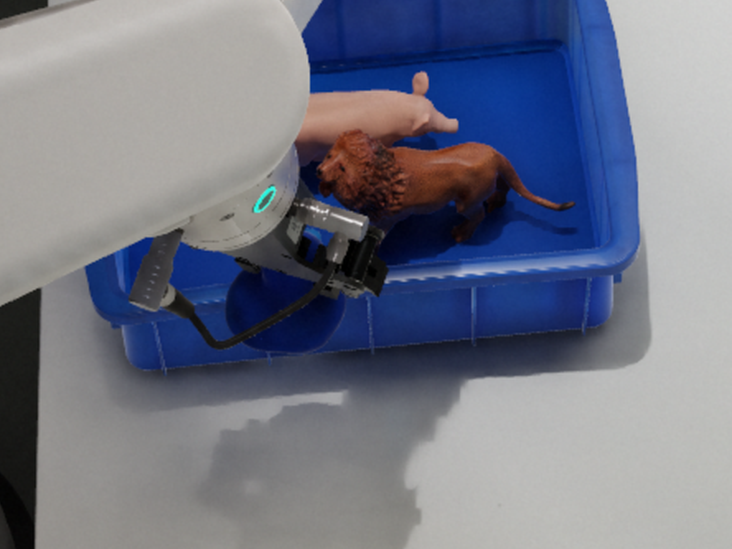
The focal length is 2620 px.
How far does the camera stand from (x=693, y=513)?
1158mm

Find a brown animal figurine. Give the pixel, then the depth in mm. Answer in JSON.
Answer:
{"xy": [391, 177], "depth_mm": 1183}

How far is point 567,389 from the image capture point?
46.90 inches

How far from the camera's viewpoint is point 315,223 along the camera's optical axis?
956 mm

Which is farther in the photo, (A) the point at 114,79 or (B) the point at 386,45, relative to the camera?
(B) the point at 386,45

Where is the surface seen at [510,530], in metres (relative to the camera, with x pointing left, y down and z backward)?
(-0.064, 0.113, -1.157)

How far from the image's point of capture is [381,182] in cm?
117.8

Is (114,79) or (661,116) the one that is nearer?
(114,79)

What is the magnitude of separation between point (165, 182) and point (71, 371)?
1.492 feet

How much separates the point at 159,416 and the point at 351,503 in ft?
0.324

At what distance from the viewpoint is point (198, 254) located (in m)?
1.231

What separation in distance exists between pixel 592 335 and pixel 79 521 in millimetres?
248

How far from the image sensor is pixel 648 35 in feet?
4.229

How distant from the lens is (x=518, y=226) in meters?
1.232

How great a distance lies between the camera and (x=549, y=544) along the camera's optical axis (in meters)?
1.153

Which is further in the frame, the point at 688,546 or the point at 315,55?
the point at 315,55

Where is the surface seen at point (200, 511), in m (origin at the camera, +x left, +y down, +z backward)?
(0.074, 0.106, -1.167)

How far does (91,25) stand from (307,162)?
0.481 metres
